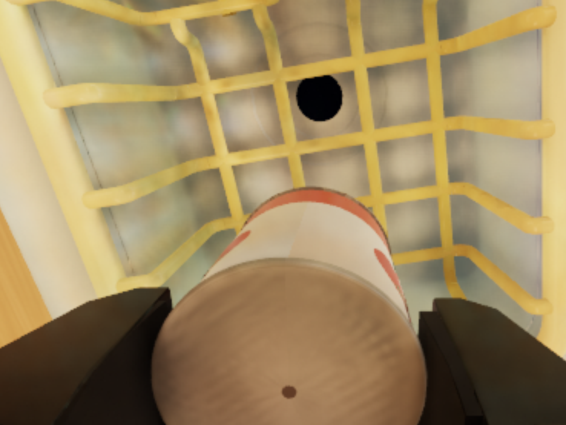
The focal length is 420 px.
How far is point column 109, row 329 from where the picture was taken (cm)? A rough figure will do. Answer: 7 cm or so.
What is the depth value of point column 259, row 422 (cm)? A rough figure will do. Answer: I'd say 7 cm.
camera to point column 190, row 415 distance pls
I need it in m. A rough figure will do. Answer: Roughly 0.07 m.
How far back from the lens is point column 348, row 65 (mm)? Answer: Roughly 148 mm from the viewpoint.
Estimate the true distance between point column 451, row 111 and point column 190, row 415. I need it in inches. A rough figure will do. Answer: Around 5 in, point to point.
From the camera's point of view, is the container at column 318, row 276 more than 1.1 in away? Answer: Yep.
